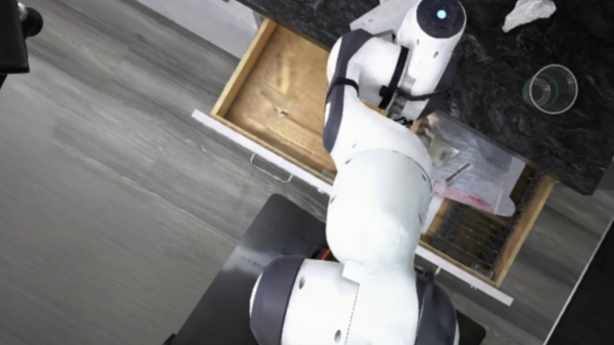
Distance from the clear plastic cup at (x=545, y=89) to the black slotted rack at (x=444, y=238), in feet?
My estimate is 1.3 feet.
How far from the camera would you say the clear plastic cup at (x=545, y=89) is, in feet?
Somewhere near 3.6 feet.
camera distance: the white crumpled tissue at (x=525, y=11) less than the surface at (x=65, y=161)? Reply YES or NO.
YES.
